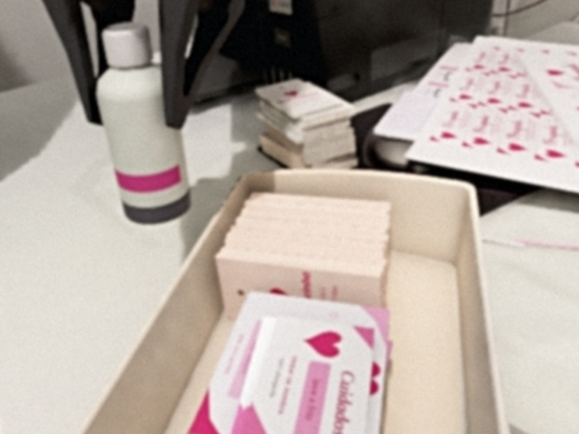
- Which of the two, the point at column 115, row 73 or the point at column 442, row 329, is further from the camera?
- the point at column 442, row 329
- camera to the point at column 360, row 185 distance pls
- 32.2 centimetres
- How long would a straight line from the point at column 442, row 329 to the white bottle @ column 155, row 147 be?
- 18.3 centimetres
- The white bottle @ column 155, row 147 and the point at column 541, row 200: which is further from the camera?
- the point at column 541, row 200
